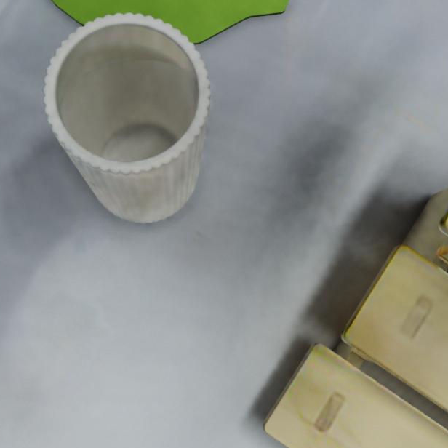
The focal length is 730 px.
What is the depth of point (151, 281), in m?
0.515
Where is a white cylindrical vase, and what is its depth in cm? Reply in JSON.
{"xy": [134, 132], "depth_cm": 52.5}
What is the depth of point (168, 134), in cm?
52.4
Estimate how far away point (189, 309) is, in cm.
51.3
